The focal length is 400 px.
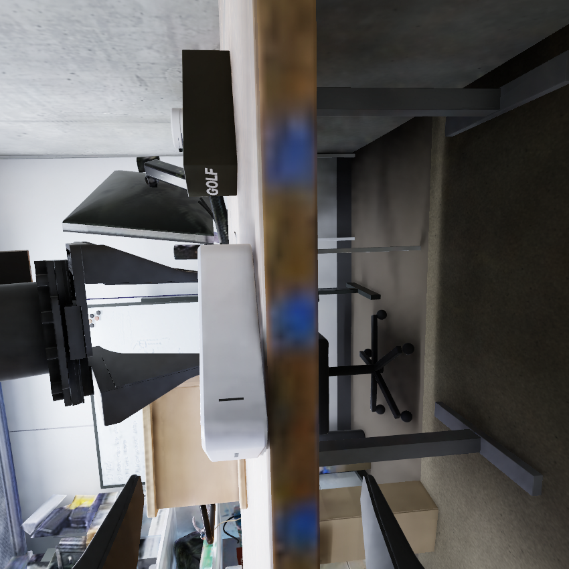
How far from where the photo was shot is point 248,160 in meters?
0.213

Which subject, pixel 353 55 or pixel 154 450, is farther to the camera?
pixel 353 55

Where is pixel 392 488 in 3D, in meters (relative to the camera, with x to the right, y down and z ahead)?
(0.499, 0.950, 1.840)

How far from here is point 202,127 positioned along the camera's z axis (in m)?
0.333

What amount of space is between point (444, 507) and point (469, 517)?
0.619 ft

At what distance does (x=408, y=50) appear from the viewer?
1173 mm

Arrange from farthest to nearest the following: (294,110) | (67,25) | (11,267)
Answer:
(67,25) > (11,267) > (294,110)

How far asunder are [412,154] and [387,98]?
2.430 feet

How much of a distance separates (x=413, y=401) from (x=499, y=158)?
3.786 ft

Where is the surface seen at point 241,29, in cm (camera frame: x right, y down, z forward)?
(-2.3, -13.6, 22.0)

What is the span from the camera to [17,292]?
219 mm

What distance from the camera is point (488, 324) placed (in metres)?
1.386

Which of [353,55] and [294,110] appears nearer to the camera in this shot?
[294,110]

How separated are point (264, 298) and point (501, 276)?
4.410 ft

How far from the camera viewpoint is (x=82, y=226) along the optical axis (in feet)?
3.345

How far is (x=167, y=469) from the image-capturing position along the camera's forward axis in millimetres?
432

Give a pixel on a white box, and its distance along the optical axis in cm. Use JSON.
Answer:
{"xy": [245, 404], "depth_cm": 16.2}

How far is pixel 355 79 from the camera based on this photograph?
4.522 ft

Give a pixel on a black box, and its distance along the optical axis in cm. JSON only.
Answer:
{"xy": [209, 81], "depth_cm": 35.4}
